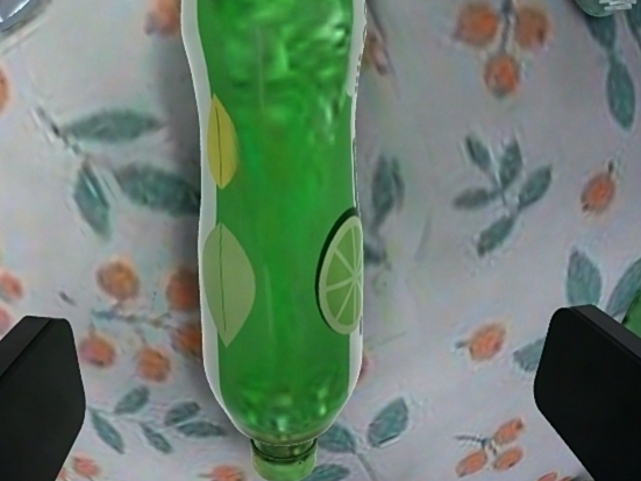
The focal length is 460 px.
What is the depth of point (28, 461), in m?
0.050
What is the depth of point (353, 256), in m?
0.149
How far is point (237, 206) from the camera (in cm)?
14.0
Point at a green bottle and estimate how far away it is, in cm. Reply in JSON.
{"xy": [279, 135], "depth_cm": 13.2}
